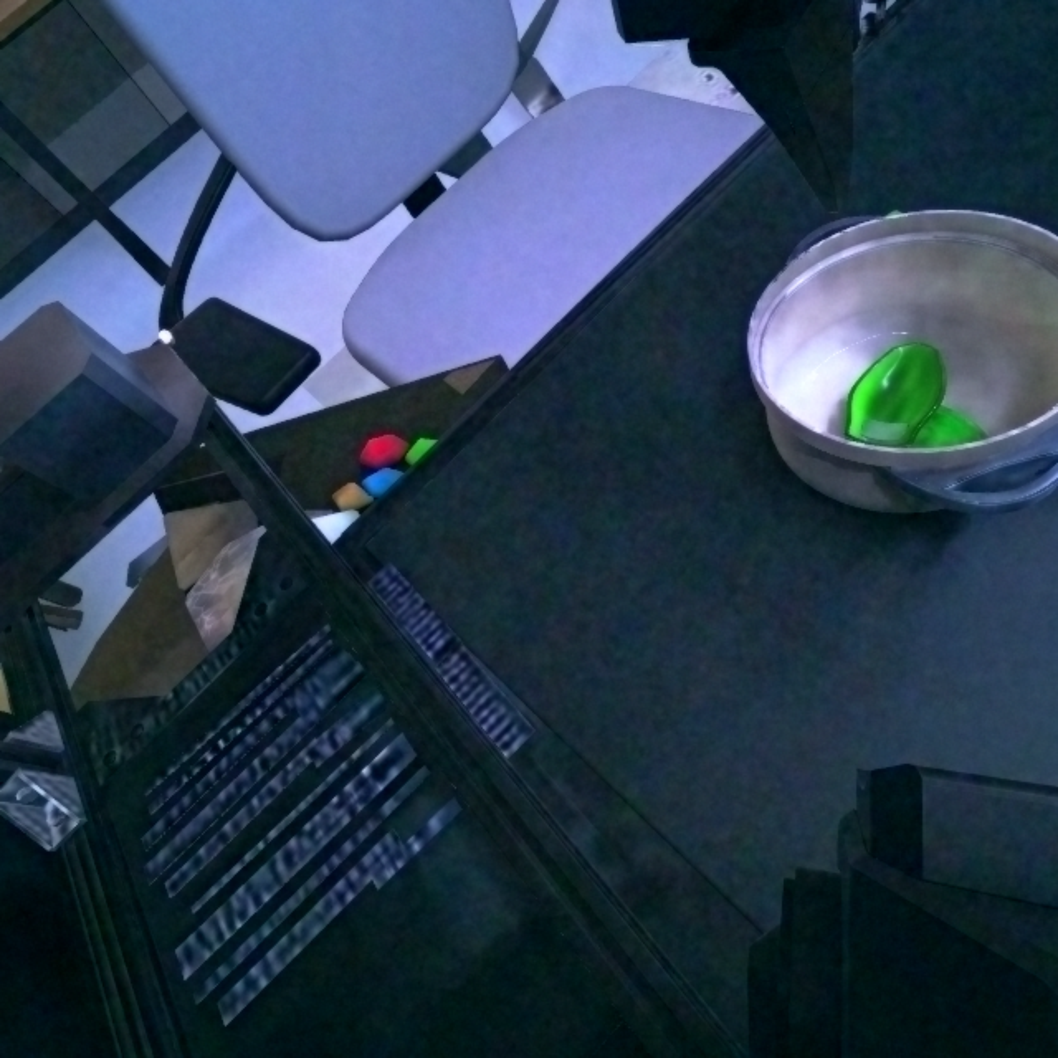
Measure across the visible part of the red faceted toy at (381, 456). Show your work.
Real size ~ 3.2 cm
Edge pixels: (374, 469), (394, 435)
Size in the image = sqrt((394 - 374)**2 + (469 - 435)**2) = 39 px
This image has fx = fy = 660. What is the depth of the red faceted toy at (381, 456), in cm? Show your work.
Depth = focal length * real size / size in the image = 660 * 3.2 / 39 = 54.2 cm
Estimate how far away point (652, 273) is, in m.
0.39
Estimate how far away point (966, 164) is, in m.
0.34
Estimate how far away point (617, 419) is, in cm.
34.5
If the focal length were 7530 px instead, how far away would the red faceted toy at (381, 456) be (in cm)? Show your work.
Depth = focal length * real size / size in the image = 7530 * 3.2 / 39 = 617.8 cm
